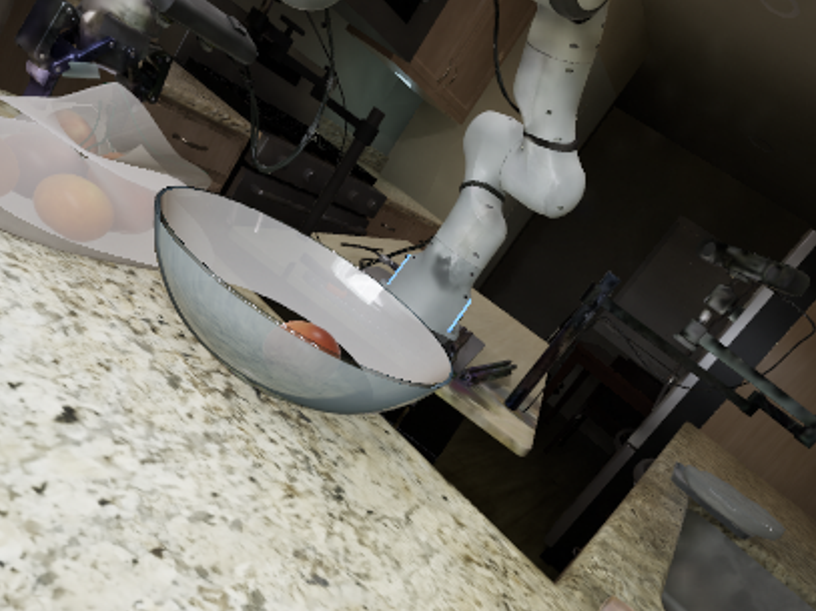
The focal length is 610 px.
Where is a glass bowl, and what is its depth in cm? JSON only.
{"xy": [197, 235], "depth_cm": 57.1}
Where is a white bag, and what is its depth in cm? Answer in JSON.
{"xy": [53, 177], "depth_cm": 50.0}
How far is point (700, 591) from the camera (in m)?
1.30
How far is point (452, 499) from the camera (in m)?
0.58
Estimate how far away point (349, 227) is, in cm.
246.2
